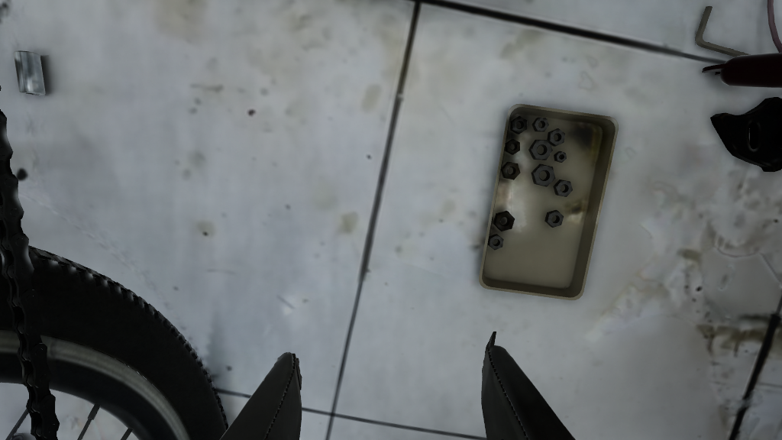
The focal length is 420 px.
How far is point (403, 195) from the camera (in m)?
0.393
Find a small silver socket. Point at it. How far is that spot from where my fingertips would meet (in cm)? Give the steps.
Where the fingertips would meet: at (392, 365), depth ≈ 10.2 cm
Small silver socket: at (27, 68), depth ≈ 36.2 cm
Ahead = object depth − fingertip depth = 36.2 − 10.2 = 26.0 cm
Right of the fingertips ≈ -31.8 cm
Down from the fingertips ≈ -16.8 cm
Straight-line distance = √(ahead² + right² + down²) = √(26.0² + (-31.8)² + (-16.8)²) = 44.4 cm
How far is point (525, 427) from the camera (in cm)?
7.3
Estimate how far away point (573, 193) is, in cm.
39.0
